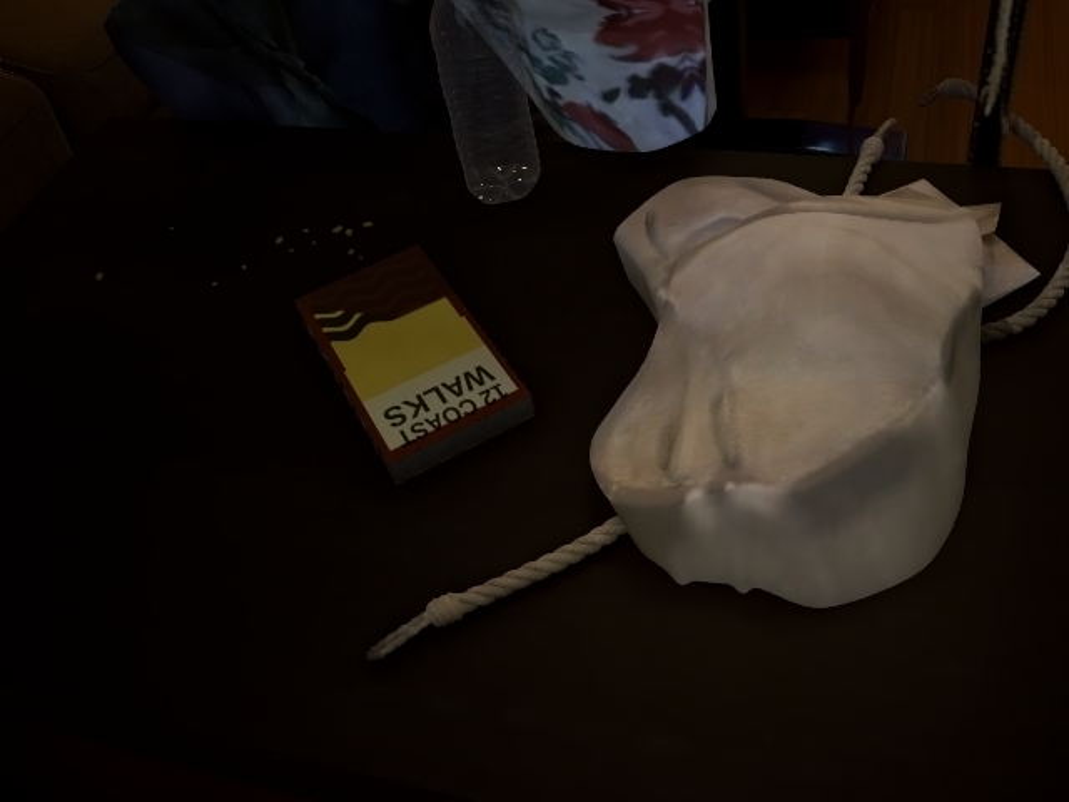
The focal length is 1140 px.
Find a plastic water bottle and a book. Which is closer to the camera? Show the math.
Plastic water bottle: at (510, 156), depth ≈ 86.4 cm
Book: at (395, 376), depth ≈ 75.8 cm
Compare the depths: 75.8 < 86.4
Answer: book
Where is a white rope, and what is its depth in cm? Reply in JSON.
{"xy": [1013, 323], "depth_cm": 72.4}
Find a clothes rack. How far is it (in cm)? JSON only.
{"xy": [986, 131], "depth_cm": 83.0}
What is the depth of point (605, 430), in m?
0.693
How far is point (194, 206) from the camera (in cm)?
96.7
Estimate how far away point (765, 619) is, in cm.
61.7
